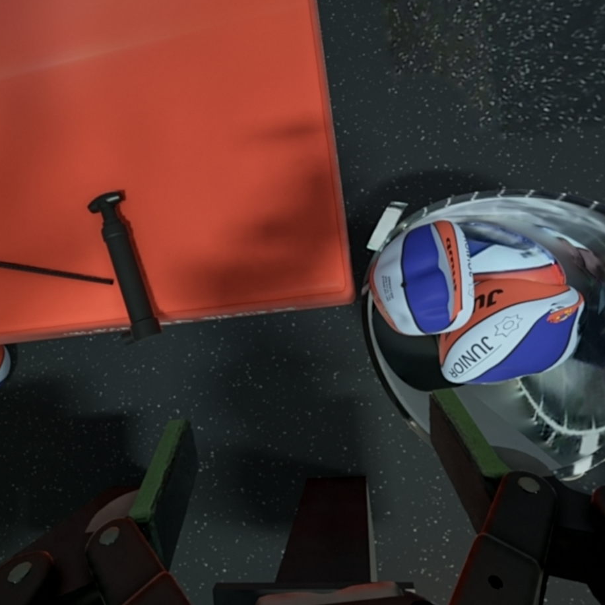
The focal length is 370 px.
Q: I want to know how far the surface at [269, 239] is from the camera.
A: 0.495 m
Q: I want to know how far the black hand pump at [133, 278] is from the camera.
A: 0.491 m
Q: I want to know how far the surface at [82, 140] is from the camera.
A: 0.542 m
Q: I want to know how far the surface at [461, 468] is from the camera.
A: 0.118 m
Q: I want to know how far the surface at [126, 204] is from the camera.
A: 0.528 m
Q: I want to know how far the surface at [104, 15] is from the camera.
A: 0.543 m
